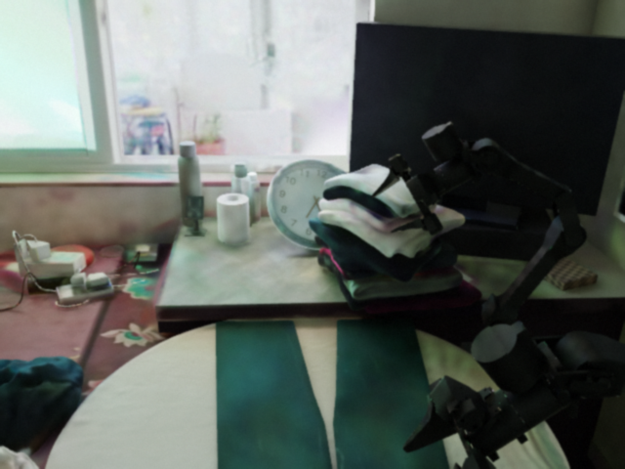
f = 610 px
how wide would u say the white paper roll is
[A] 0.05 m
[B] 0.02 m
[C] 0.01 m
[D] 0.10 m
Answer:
[D] 0.10 m
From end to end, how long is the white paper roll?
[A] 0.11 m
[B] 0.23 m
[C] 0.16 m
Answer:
[C] 0.16 m
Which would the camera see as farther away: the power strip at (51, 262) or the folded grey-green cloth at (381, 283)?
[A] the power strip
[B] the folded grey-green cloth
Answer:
[A] the power strip
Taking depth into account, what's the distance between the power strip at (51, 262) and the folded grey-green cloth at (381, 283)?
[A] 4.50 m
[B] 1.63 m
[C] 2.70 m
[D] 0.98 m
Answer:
[D] 0.98 m
